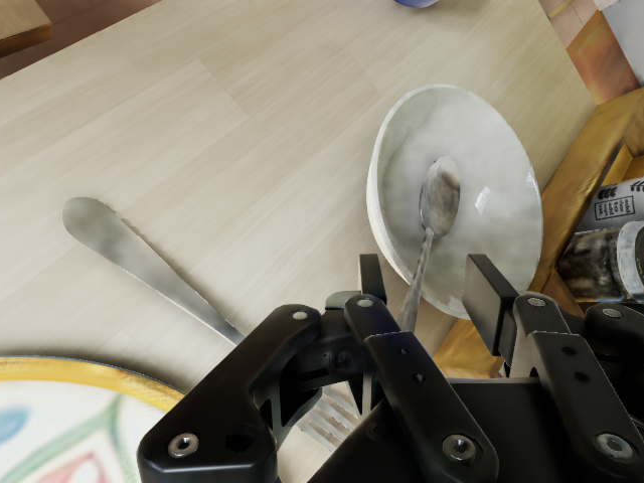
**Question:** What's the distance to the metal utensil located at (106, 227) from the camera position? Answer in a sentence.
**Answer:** Seen from the camera, the metal utensil located at (106, 227) lies at a depth of 0.210 m.

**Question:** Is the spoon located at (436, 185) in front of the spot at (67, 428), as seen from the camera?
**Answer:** No

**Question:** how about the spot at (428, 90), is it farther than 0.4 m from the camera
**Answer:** No

